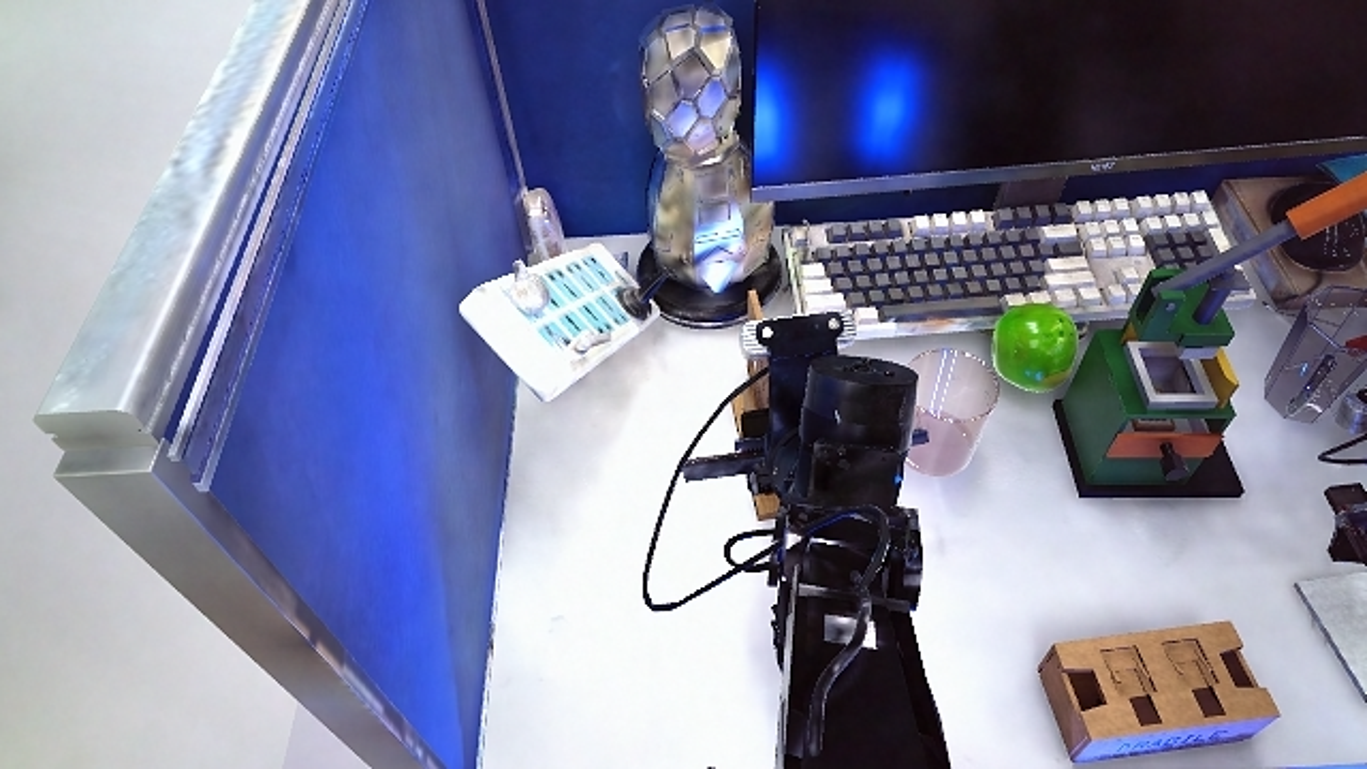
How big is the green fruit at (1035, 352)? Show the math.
Physical size: about 7.9 cm
Opposite edges: (1035, 303), (1035, 390)
Apparent size = 390 - 303 = 87 px
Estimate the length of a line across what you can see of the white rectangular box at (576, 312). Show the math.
Physical size: about 9.8 cm
Opposite edges: (539, 262), (608, 354)
Apparent size = sqrt((608 - 539)^2 + (354 - 262)^2) = 115 px
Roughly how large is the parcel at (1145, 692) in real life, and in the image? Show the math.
Physical size: about 13.7 cm
Opposite edges: (1051, 705), (1253, 678)
Apparent size = sqrt((1253 - 1051)^2 + (705 - 678)^2) = 204 px
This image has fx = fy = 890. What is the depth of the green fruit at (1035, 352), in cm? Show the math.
Depth = focal length * physical size / apparent size = 890 * 7.9 / 87 = 80.8 cm
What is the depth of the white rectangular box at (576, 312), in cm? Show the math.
Depth = focal length * physical size / apparent size = 890 * 9.8 / 115 = 75.8 cm
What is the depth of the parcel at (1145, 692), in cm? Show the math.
Depth = focal length * physical size / apparent size = 890 * 13.7 / 204 = 59.8 cm
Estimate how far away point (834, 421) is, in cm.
47.4
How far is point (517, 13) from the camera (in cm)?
79.2
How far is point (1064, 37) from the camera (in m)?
0.669
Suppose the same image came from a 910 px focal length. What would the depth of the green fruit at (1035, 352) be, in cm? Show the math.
Depth = focal length * physical size / apparent size = 910 * 7.9 / 87 = 82.6 cm
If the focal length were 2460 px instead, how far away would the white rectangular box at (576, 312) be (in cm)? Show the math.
Depth = focal length * physical size / apparent size = 2460 * 9.8 / 115 = 209.6 cm
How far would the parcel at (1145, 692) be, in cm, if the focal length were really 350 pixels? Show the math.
Depth = focal length * physical size / apparent size = 350 * 13.7 / 204 = 23.5 cm
